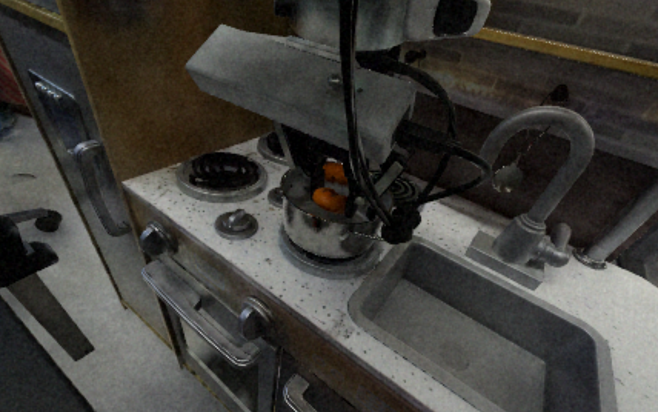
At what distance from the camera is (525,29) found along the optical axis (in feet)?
1.308

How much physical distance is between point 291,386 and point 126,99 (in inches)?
16.25

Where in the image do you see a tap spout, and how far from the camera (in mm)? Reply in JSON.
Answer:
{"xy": [578, 148], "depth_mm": 315}

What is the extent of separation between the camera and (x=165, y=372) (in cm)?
71.3

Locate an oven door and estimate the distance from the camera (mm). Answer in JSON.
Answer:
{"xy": [255, 369], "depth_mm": 447}

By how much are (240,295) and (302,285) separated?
0.309ft

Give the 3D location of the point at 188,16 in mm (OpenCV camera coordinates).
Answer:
(-182, -238, 406)

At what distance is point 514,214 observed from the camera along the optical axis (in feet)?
1.649

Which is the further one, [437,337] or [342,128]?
[437,337]

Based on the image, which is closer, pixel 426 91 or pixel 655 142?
pixel 655 142

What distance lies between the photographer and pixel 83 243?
101.3 centimetres

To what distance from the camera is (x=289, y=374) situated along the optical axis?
37.6 centimetres

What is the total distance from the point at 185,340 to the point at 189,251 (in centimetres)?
38.0

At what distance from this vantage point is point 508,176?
1.457ft

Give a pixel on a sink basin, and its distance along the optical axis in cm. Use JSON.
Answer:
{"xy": [411, 303], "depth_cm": 40.5}

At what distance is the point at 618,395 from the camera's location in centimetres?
27.0

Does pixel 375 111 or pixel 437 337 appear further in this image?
pixel 437 337

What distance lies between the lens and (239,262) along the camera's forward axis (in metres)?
0.329

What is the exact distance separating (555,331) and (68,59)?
661mm

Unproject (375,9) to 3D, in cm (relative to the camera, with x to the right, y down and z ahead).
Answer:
(2.6, -10.7, 17.9)
